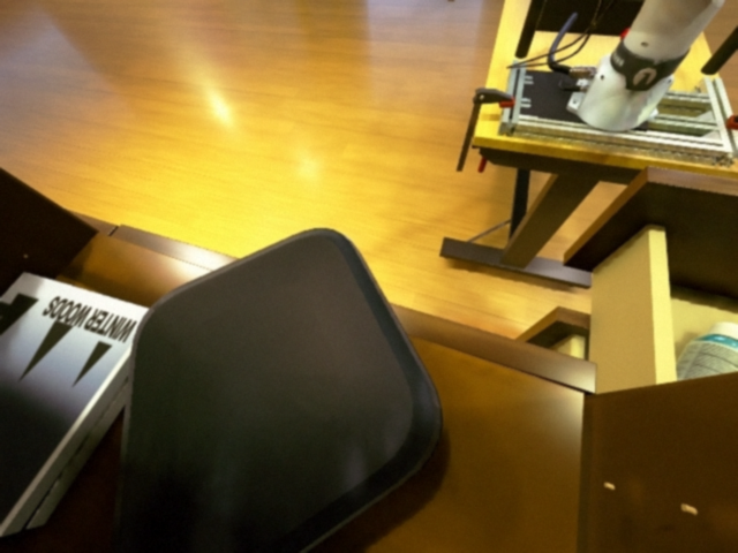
the black case @ [264, 442] z distance from camera (m): 0.099
the point at [475, 159] z distance from camera (m): 1.696
the point at [650, 93] distance from the point at [657, 326] (m): 0.704
the black case @ [264, 442] → the point at [475, 159] length (m): 1.885
the point at [435, 485] to the point at [528, 304] straight line (m): 1.324
